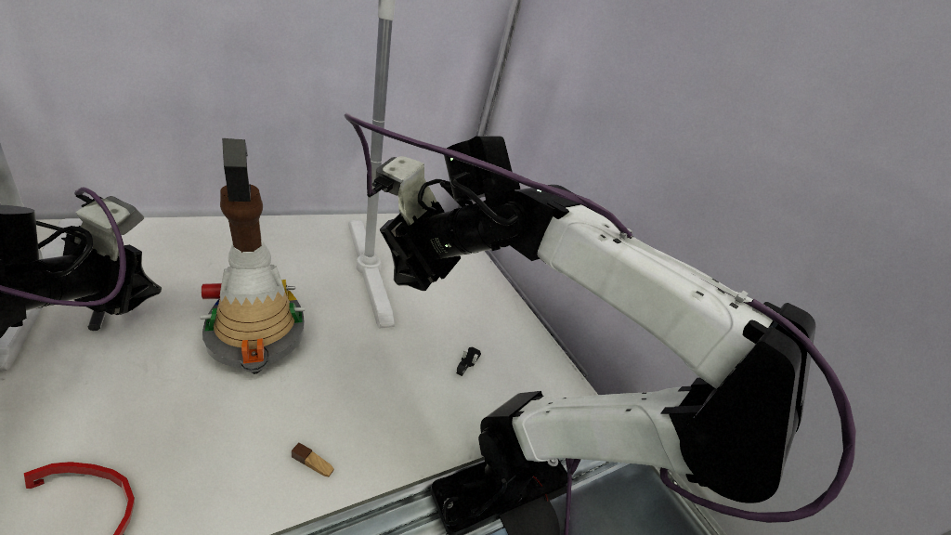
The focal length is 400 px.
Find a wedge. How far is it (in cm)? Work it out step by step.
Pixel: (320, 463)
Endpoints: (293, 448), (332, 471)
Apparent size = √((332 − 293)² + (471 − 448)²) = 45 px
Actual size ≈ 5.9 cm
Distance = focal length × actual size / apparent size = 400 × 5.9 / 45 = 52.4 cm
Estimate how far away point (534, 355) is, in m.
0.796
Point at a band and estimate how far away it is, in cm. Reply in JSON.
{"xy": [73, 468], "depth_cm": 45.1}
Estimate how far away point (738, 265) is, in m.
0.548
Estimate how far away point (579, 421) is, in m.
0.406
